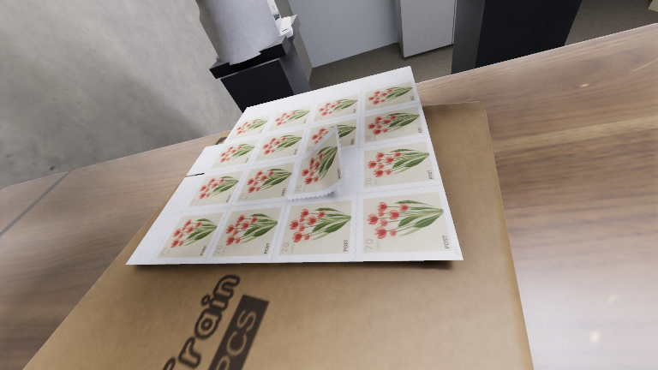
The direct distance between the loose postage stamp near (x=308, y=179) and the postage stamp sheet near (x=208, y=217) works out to 42 mm.
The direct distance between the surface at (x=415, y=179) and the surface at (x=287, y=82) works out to 479 mm.
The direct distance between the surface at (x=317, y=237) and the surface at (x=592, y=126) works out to 197 mm.
